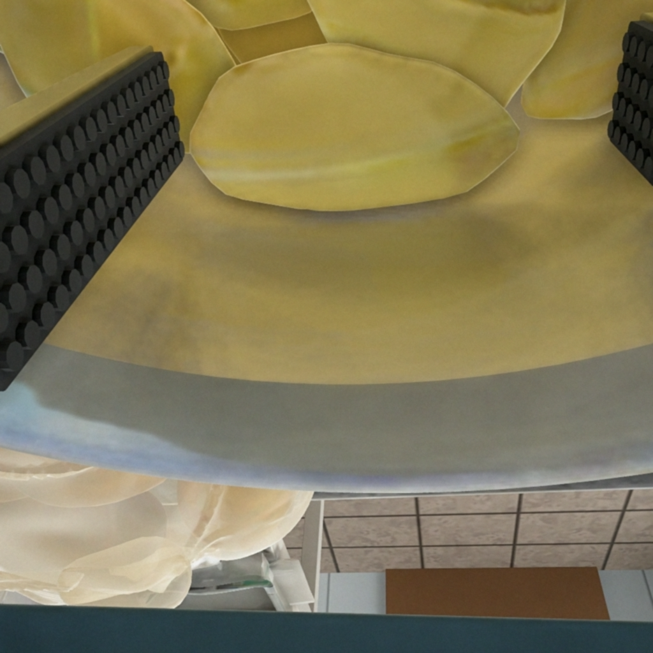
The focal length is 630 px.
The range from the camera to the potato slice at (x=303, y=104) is 13 centimeters.
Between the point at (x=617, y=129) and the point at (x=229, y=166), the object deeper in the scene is the point at (x=229, y=166).
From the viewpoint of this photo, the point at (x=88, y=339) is 12 centimeters away.
